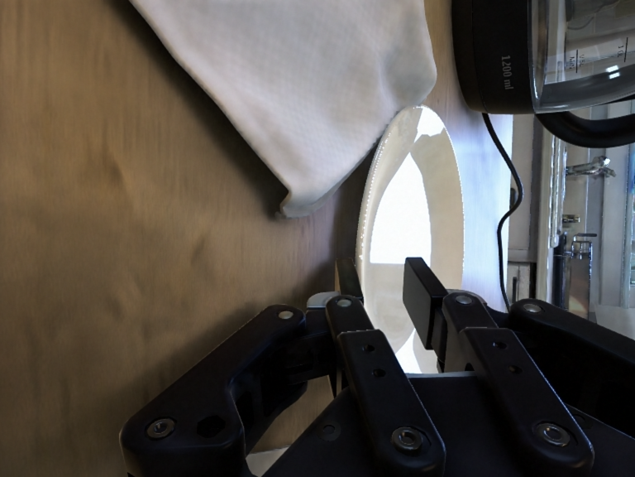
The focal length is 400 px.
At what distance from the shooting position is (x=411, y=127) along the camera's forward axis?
21.4cm

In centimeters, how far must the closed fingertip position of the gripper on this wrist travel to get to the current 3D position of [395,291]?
6.6

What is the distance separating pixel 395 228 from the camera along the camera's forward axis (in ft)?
0.747

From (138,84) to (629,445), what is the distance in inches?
5.10

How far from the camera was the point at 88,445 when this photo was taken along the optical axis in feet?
0.295

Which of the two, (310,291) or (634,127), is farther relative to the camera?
(634,127)

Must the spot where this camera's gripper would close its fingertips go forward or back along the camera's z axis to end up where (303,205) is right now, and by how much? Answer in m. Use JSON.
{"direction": "back", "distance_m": 0.033}

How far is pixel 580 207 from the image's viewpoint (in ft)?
5.804

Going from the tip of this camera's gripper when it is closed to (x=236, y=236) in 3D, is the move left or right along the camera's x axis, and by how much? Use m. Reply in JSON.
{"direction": "left", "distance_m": 0.052}

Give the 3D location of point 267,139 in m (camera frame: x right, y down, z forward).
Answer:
(-0.015, -0.029, 0.115)

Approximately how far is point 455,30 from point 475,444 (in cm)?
32.1

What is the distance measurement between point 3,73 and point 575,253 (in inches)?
80.70

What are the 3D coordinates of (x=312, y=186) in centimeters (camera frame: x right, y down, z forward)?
(-0.2, -1.7, 12.8)

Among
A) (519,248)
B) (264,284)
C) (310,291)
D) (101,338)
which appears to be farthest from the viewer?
(519,248)

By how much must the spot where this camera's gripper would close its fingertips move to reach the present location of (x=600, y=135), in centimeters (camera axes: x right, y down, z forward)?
(25.0, -11.8, 21.6)

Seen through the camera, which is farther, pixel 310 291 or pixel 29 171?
pixel 310 291

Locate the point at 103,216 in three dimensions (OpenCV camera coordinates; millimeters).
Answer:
(-49, -5, 91)

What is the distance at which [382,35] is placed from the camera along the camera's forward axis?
0.560 ft

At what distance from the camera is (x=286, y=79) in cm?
13.0

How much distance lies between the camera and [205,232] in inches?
4.56

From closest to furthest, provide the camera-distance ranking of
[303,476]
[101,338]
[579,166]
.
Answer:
[303,476]
[101,338]
[579,166]

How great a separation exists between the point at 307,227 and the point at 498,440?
10.2cm

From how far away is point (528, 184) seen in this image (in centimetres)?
136.4

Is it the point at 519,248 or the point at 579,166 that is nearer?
the point at 519,248

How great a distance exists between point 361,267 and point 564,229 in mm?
1979

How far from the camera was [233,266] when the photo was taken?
0.412 feet

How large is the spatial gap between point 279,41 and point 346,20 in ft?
0.126
